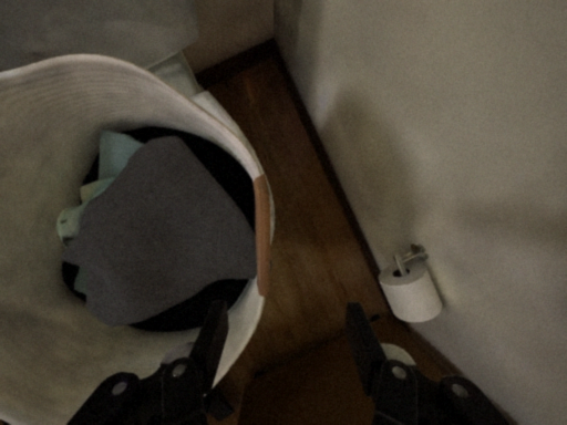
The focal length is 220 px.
Operator: Where along the depth axis is the white toilet paper roll at <400, 293>, counting from the camera?
Robot: Approx. 53.1cm.
Operator: Now determine: the gray towel at <150, 266> or pixel <424, 196>, which is farther from the camera?
Robot: Pixel <424, 196>.
Operator: Which lies at the greater depth: pixel <62, 111> or pixel <82, 287>?
Robot: Pixel <82, 287>.
Operator: Checking: how far is pixel <486, 225> from my camera right now?
Robot: Approx. 34.3cm.
Operator: how far apart the white toilet paper roll at <400, 293> and the gray towel at <150, 266>
Robot: Approx. 53.1cm.
Operator: I'd like the distance from the camera to pixel <515, 361>.
Robot: Approx. 42.0cm.
Operator: What's the range from the camera to pixel <495, 169>?
Robot: Approx. 29.1cm.
Operator: what is distance of pixel <245, 113> to the camera
Robot: Approx. 100.9cm.
